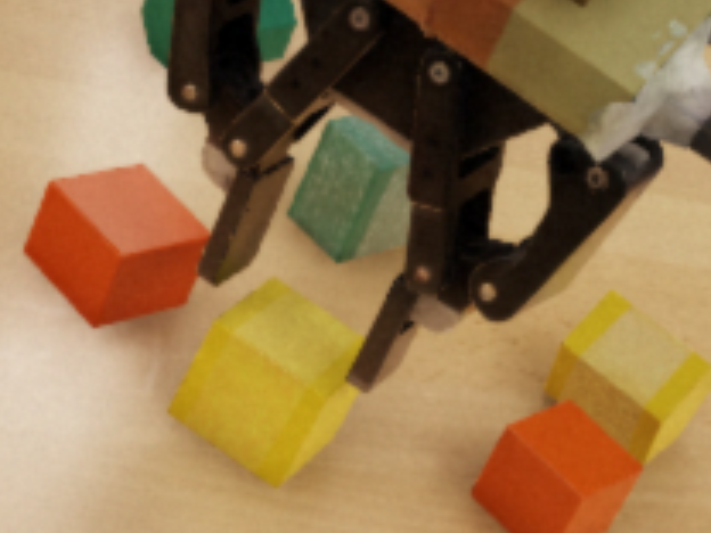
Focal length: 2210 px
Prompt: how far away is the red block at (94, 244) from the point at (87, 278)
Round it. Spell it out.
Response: One centimetre.

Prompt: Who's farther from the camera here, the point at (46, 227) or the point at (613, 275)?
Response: The point at (613, 275).

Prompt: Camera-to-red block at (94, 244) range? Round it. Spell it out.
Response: Sixty-three centimetres.

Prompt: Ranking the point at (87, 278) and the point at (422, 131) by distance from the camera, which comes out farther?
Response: The point at (87, 278).

